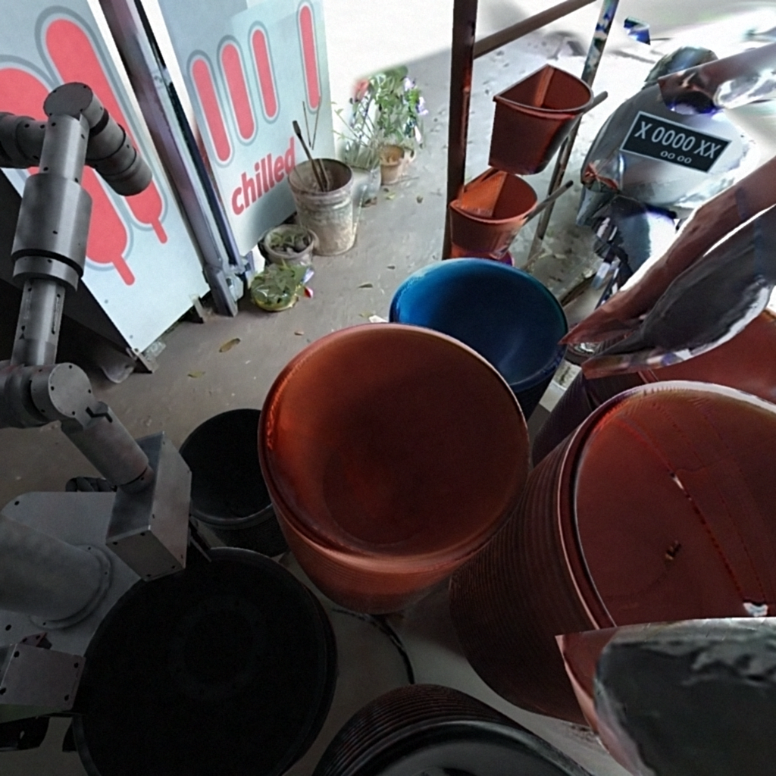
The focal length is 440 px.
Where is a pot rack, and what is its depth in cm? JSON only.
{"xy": [467, 10], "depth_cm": 61.5}
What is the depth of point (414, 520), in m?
0.62
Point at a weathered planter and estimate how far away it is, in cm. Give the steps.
Position in the image: (326, 200)
Edges: (290, 188), (352, 190)
Apparent span = sqrt((352 - 290)^2 + (190 - 188)^2) = 62 px
Physical span ≈ 28.4 cm
Depth = focal length * physical span / apparent span = 440 * 28.4 / 62 = 201.5 cm
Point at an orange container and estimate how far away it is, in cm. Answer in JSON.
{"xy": [343, 457], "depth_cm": 65.6}
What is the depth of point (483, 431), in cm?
56.0
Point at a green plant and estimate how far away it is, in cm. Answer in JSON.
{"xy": [277, 290], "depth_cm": 198.7}
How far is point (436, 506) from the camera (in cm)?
62.8
